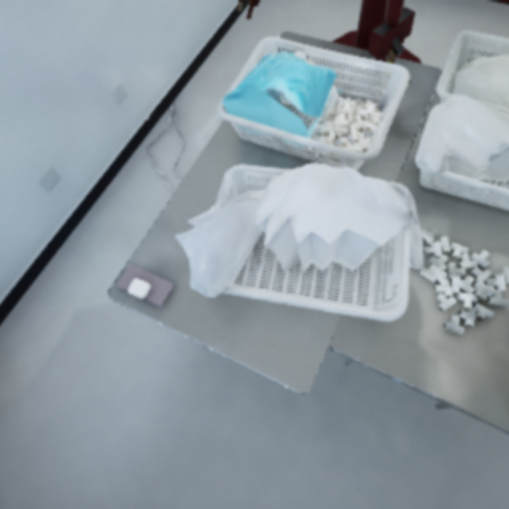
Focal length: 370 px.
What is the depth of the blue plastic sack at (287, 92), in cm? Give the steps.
Actual size ≈ 24.5 cm
Edges: (245, 78), (324, 106)
Size in pixels = √((324 − 245)² + (106 − 78)²) = 84 px
Distance from the camera = focal length × actual size ÷ size in pixels = 370 × 24.5 ÷ 84 = 107.9 cm
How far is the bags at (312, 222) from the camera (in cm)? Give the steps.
Actual size ≈ 57.8 cm
Edges: (179, 241), (416, 209)
Size in pixels = √((416 − 179)² + (241 − 209)²) = 239 px
Distance from the camera = focal length × actual size ÷ size in pixels = 370 × 57.8 ÷ 239 = 89.5 cm
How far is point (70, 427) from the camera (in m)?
1.61
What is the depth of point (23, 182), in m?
1.65
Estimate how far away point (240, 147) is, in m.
1.21
